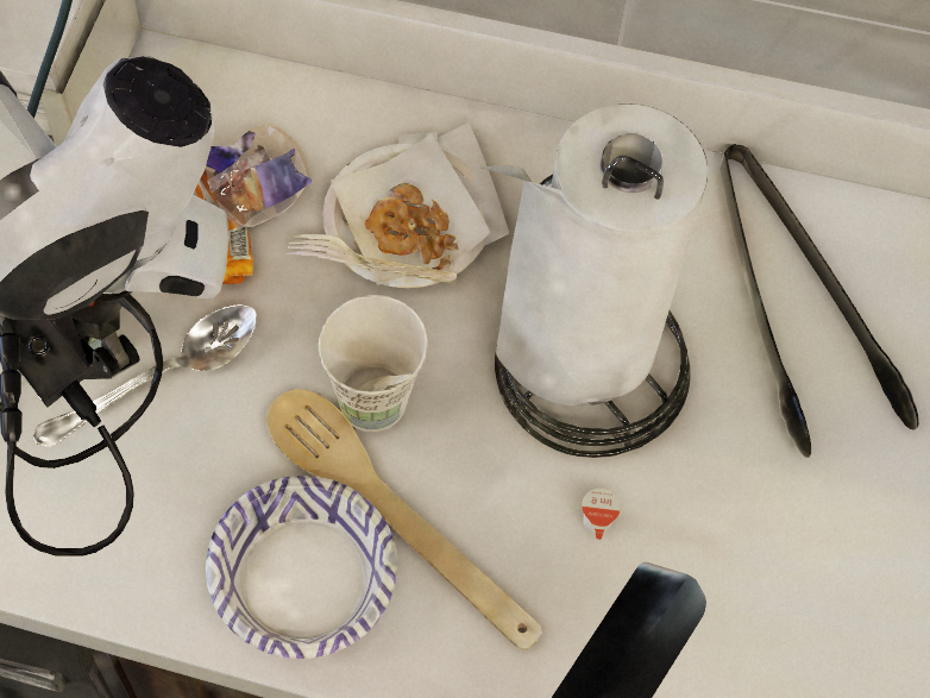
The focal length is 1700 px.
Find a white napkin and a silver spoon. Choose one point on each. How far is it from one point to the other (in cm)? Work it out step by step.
White napkin: at (439, 177), depth ~ 154.5 cm
Silver spoon: at (239, 312), depth ~ 149.0 cm
Difference across the image ~ 21.5 cm
Depth difference = 154.5 - 149.0 = 5.5 cm
Distance = sqrt(difference across the image**2 + depth difference**2) = sqrt(21.5**2 + 5.5**2) = 22.2 cm
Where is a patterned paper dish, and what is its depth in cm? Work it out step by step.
Position in the image: (319, 561)
Opposite edges: (206, 567), (396, 567)
Apparent size = 396 - 206 = 190 px
Real size ~ 15.2 cm
Distance from the camera = focal length * real size / apparent size = 1700 * 15.2 / 190 = 136.0 cm
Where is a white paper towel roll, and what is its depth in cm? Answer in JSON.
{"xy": [615, 308], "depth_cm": 126.9}
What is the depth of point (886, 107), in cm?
147.3
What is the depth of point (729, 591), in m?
1.371
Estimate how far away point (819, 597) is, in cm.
136.6
